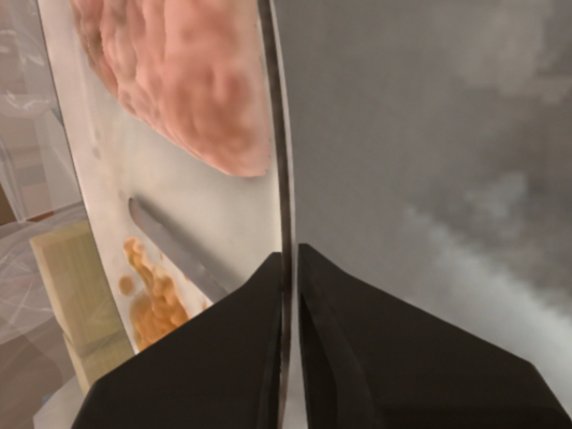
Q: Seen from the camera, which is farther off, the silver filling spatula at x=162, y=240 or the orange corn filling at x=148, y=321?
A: orange corn filling
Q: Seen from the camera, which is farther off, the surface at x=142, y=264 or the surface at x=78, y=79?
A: surface at x=142, y=264
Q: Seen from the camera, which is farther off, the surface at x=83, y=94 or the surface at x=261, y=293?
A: surface at x=83, y=94
